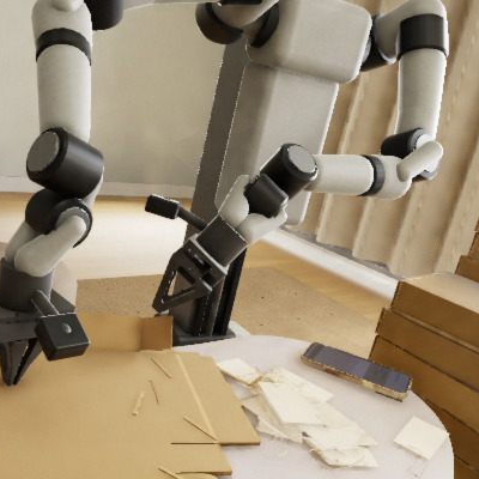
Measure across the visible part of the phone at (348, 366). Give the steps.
True size ≈ 16.7 cm
Edge pixels: (304, 350), (409, 389)
Size in pixels = sqrt((409 - 304)^2 + (389 - 350)^2) = 112 px
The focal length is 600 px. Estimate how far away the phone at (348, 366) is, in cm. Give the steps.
Distance = focal length * true size / size in pixels = 600 * 16.7 / 112 = 89.5 cm
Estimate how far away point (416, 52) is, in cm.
103.4
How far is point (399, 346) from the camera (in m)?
1.049
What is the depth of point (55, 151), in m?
0.607
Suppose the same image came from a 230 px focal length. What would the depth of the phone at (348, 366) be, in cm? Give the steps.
Distance = focal length * true size / size in pixels = 230 * 16.7 / 112 = 34.3 cm
